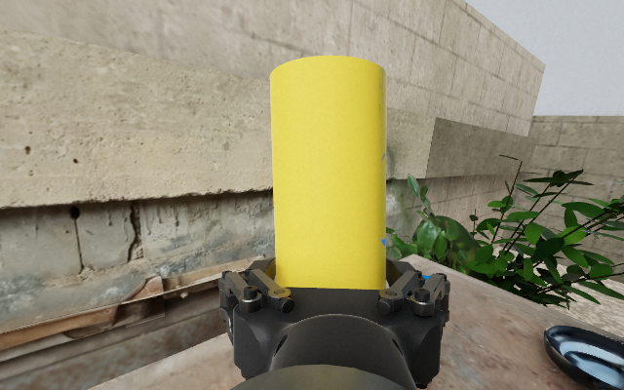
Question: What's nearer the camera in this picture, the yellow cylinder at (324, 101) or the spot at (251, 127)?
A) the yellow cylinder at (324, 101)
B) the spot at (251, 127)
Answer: A

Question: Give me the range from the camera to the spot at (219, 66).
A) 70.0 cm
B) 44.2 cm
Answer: A

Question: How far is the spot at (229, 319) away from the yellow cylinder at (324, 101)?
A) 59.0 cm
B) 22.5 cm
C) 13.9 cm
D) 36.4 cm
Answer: C

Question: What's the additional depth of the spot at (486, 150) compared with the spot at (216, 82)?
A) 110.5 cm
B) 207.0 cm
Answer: A

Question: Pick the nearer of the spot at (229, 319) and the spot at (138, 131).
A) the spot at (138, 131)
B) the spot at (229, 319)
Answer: B

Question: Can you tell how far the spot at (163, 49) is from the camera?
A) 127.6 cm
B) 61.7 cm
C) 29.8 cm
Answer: B

